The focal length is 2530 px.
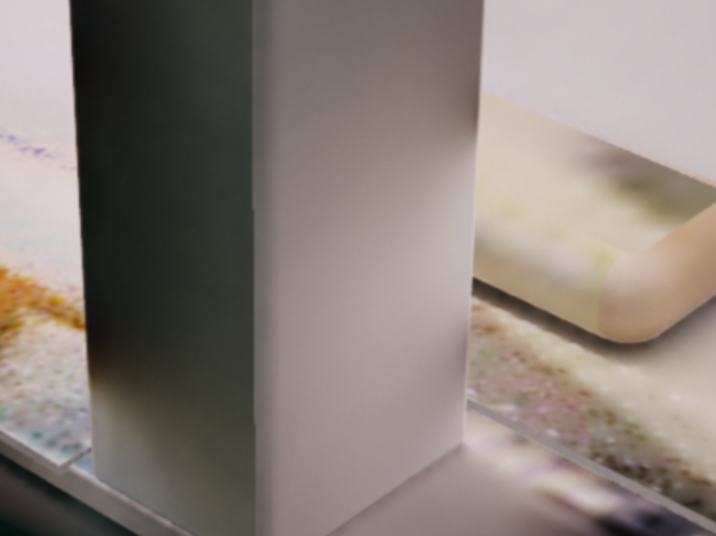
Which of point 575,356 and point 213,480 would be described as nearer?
point 213,480

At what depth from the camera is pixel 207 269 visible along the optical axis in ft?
1.250

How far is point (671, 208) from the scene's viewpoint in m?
0.465

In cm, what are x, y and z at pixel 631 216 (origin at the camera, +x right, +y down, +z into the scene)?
(5.0, -0.9, 46.2)

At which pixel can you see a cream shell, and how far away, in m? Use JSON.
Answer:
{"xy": [637, 272], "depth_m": 0.449}

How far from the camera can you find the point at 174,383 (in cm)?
39.8

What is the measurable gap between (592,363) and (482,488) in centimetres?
4.0

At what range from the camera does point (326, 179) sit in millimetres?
375

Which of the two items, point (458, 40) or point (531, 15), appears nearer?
point (458, 40)

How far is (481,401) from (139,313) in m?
0.074

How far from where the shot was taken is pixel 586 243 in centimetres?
45.5

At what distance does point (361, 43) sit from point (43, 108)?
0.175m

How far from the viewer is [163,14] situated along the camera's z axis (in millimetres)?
364

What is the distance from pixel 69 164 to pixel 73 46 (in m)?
0.131

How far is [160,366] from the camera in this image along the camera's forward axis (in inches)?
15.71

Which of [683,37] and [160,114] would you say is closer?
[160,114]

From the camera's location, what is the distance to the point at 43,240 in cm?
48.6

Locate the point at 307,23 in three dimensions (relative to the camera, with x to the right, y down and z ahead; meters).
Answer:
(-0.007, -0.035, 0.357)
